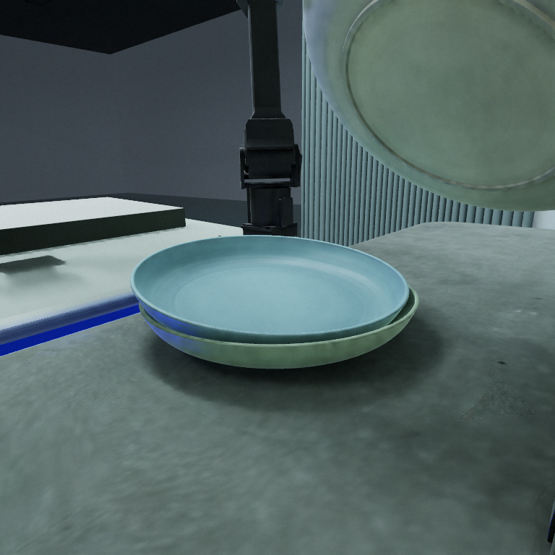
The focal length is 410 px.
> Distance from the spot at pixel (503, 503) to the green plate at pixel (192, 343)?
Roughly 15.6cm in a straight line.
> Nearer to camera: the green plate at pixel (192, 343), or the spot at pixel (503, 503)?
That would be the spot at pixel (503, 503).
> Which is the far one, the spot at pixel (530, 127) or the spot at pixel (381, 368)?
The spot at pixel (381, 368) is the farther one.
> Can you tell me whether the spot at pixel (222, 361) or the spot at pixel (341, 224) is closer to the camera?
It looks like the spot at pixel (222, 361) is nearer.
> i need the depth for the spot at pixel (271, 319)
Depth: 28.3cm.
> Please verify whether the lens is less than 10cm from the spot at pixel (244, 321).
No
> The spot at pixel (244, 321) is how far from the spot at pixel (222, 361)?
roughly 5.3cm
